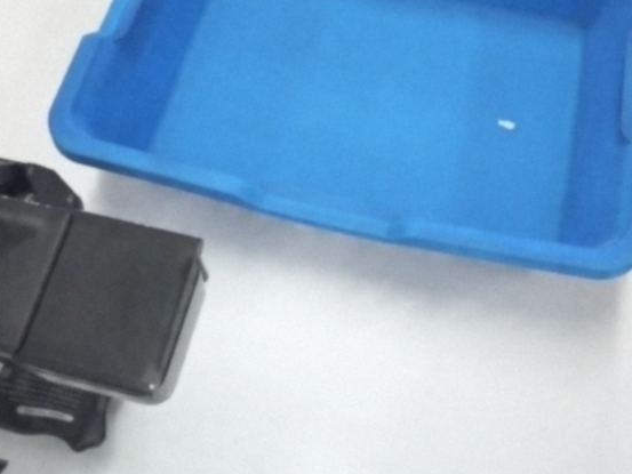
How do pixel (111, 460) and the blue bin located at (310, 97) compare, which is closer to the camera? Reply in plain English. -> Pixel (111, 460), I think.
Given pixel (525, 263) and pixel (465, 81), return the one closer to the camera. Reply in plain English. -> Pixel (525, 263) is nearer the lens.
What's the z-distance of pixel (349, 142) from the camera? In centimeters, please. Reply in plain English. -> Roughly 42.8cm from the viewpoint.
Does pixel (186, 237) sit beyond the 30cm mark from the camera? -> No.
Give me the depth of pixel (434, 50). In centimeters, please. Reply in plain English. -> Maybe 45.1cm.
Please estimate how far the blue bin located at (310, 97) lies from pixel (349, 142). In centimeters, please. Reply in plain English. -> Looks like 4.3cm.
